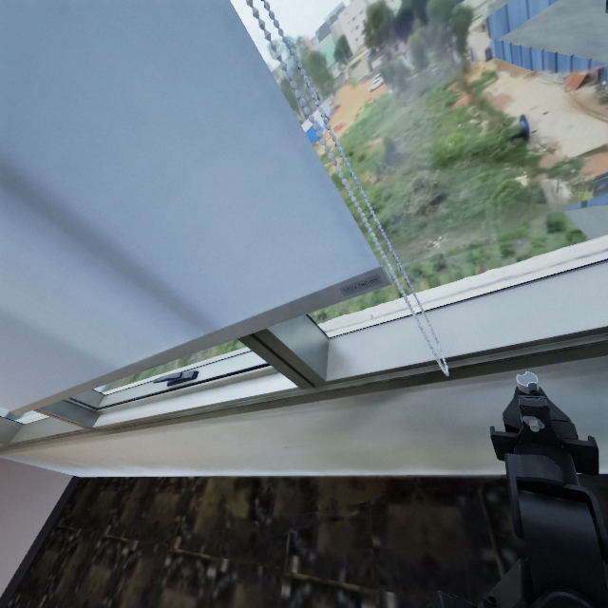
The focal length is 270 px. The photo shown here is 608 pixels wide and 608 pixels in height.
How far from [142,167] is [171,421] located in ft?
3.531

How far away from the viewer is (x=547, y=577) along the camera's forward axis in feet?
0.900

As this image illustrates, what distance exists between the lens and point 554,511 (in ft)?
0.926

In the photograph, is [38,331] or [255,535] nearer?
[38,331]

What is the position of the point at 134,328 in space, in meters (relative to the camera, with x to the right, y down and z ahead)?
(-0.319, 0.046, 0.508)

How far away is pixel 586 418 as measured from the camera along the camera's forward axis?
721 mm

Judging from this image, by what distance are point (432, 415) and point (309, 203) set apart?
2.604ft

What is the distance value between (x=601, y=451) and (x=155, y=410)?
156.3cm

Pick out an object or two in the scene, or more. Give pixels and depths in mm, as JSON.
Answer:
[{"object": "bead chain", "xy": [319, 135], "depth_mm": 211}]

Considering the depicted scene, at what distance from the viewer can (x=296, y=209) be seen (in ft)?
0.965

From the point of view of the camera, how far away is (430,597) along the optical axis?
106.9 centimetres

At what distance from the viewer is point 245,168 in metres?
0.269

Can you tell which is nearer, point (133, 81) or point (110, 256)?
point (133, 81)

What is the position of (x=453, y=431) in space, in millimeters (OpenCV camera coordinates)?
(494, 422, 891)

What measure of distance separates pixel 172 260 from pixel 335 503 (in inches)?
64.05

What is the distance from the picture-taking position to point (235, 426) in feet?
3.652

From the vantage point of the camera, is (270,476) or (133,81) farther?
(270,476)

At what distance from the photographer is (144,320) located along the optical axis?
0.485 meters
